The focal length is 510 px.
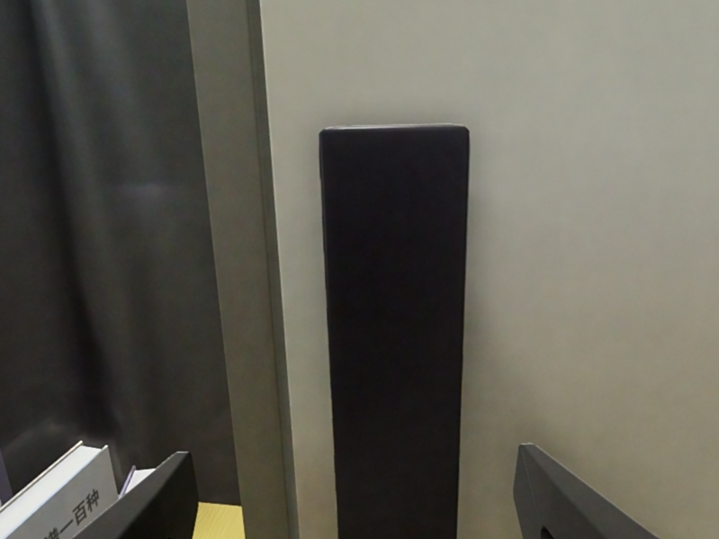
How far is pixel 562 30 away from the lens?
11.7 cm

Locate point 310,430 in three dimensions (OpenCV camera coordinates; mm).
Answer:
(-15, 49, 161)

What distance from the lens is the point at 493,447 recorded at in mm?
156

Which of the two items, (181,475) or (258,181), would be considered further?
(258,181)

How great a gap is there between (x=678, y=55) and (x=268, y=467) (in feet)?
0.530

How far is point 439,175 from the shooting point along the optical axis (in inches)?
3.84

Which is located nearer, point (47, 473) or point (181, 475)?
point (181, 475)

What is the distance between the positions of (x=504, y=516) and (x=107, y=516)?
0.412 ft

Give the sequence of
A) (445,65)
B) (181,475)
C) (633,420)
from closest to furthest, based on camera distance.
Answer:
(181,475)
(445,65)
(633,420)

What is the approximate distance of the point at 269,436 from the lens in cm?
16.4

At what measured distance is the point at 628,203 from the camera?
0.128m

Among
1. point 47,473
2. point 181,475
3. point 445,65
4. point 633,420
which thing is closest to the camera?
point 181,475

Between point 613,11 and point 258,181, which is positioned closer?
point 613,11

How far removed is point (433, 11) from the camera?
11.8 centimetres

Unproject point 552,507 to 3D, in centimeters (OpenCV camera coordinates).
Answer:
(3.2, 4.0, 8.8)

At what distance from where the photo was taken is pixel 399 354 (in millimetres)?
111

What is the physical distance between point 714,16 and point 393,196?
0.086 meters

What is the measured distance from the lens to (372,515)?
126 mm

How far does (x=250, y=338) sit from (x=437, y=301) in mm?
69

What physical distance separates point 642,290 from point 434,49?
0.083 m

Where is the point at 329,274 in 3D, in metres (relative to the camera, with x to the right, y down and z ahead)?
(-0.006, 0.001, 0.107)

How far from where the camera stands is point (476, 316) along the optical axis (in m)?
0.143

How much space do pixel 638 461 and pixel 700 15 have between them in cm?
12.0
